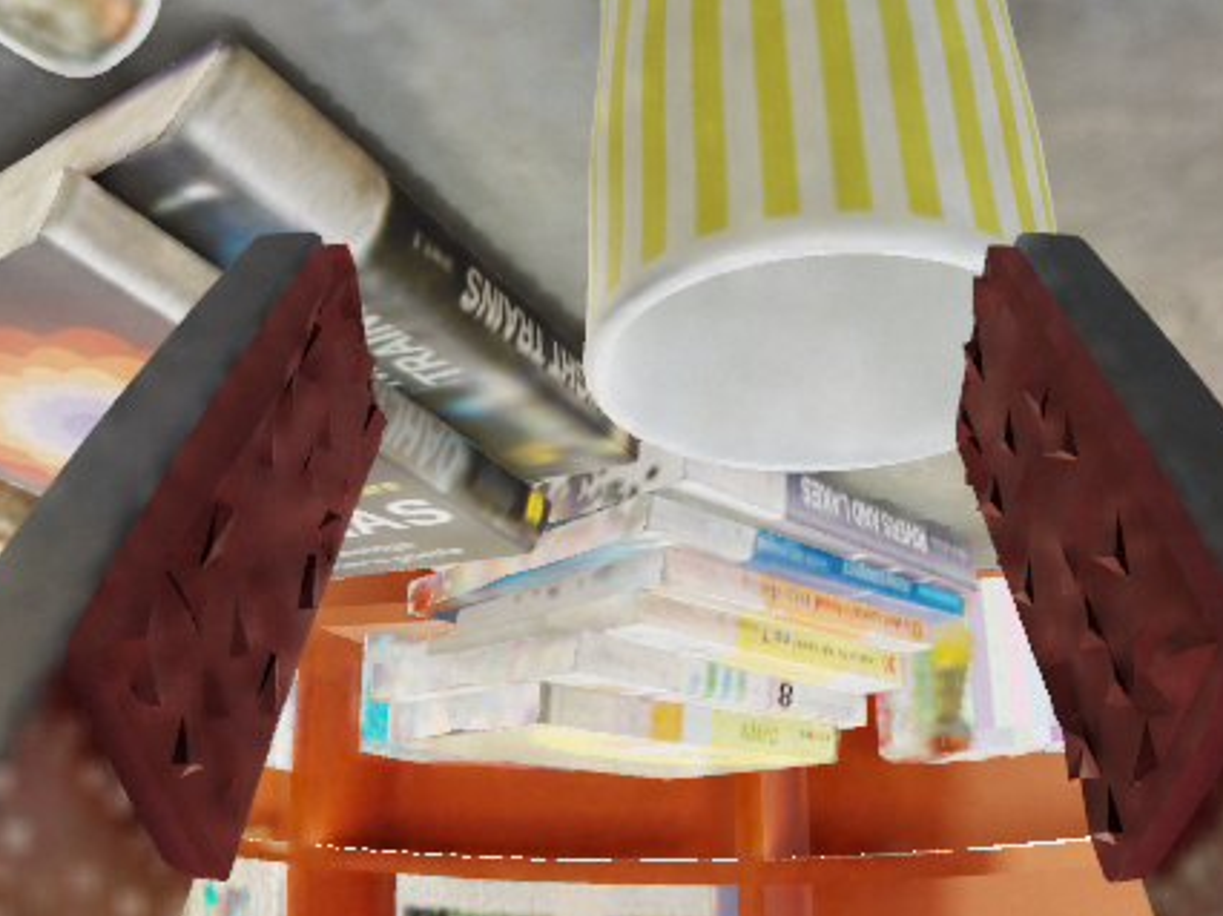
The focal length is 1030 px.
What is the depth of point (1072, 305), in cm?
5.9
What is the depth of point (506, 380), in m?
0.30
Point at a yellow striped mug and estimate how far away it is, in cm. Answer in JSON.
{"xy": [788, 150], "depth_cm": 13.2}
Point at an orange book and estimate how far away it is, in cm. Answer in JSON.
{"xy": [851, 624], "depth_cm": 50.2}
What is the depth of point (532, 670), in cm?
42.8
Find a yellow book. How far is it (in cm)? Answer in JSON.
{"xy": [785, 650], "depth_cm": 48.0}
